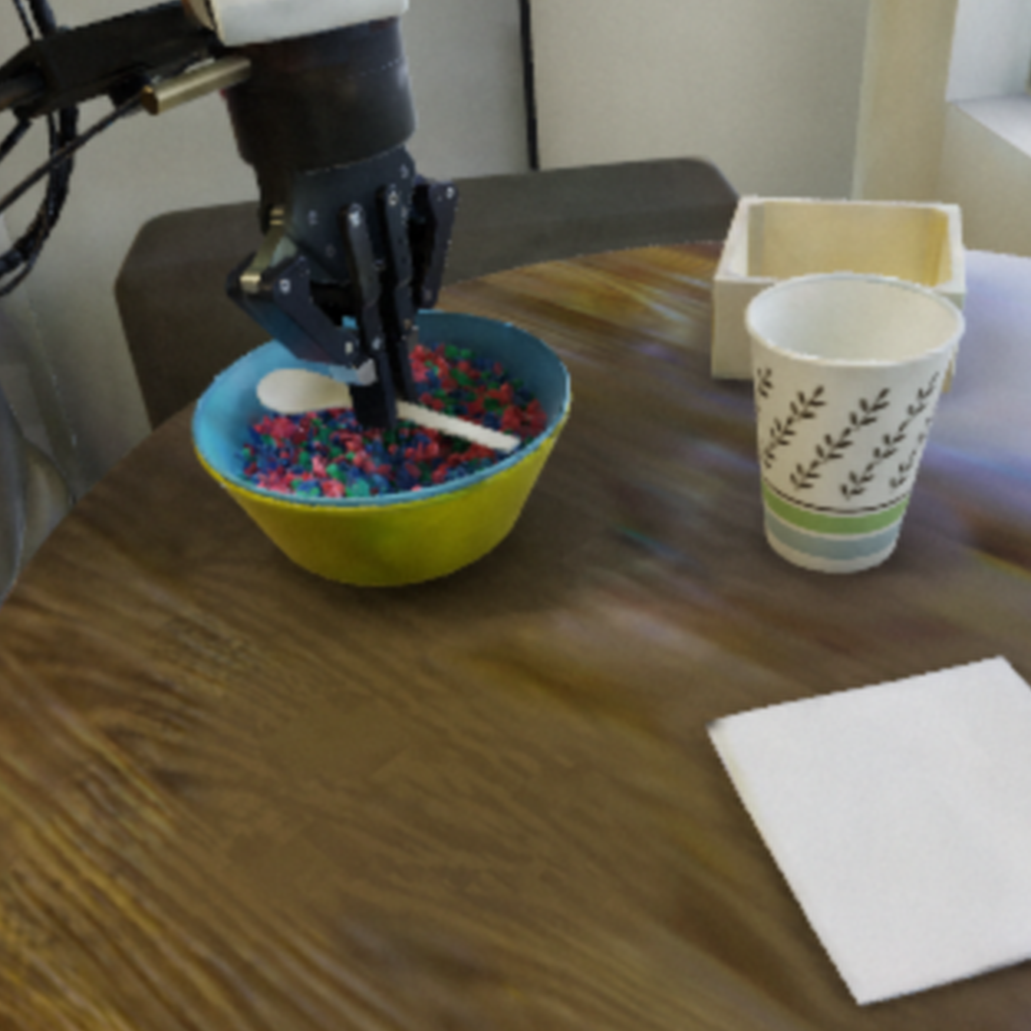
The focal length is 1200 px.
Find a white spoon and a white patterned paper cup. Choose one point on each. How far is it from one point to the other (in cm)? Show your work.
White spoon: at (311, 396), depth ≈ 59.2 cm
White patterned paper cup: at (848, 331), depth ≈ 54.7 cm
Difference across the image ≈ 25.4 cm
Depth difference = 59.2 - 54.7 = 4.5 cm
Straight-line distance = √(difference across the image² + depth difference²) = √(25.4² + 4.5²) = 25.8 cm
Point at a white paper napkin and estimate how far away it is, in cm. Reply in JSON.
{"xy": [851, 795], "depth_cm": 43.0}
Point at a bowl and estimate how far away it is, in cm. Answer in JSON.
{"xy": [228, 403], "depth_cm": 58.2}
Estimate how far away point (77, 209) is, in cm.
206.7
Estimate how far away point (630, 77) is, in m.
2.061
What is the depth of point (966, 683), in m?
0.474
